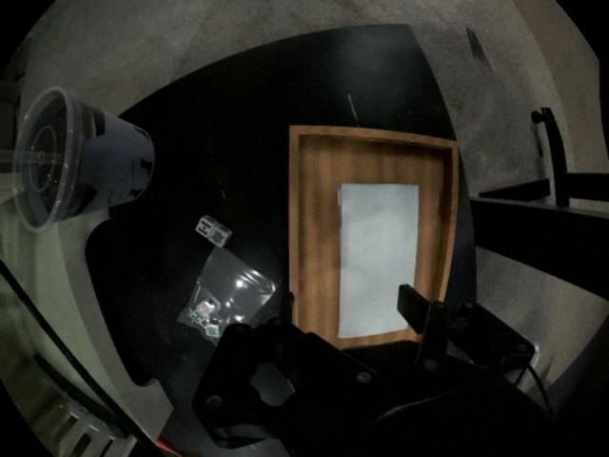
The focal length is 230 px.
camera-to-clear packet @ x=222, y=281 distance ... 22.6 centimetres
estimated depth of the white paper @ x=370, y=248 ... 22.1 centimetres
depth of the surface at x=251, y=8 ... 49.9 centimetres
the surface at x=107, y=301 depth from viewpoint ... 24.7 centimetres
